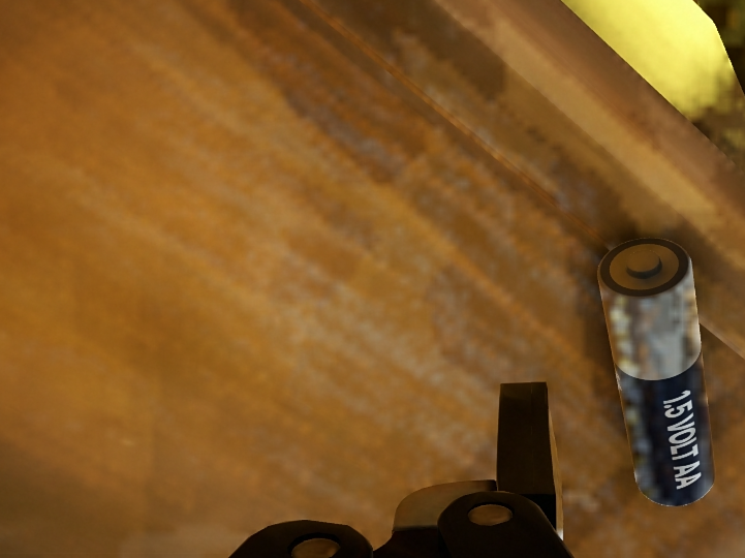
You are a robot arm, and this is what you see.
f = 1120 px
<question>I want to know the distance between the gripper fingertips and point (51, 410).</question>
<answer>10.2 cm</answer>
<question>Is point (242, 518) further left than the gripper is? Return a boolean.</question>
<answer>true</answer>
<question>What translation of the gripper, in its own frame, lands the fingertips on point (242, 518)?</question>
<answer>left 7.0 cm, then down 3.2 cm, then forward 3.9 cm</answer>
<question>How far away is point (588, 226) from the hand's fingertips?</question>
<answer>3.3 cm</answer>
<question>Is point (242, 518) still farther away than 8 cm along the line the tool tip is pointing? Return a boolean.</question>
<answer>false</answer>
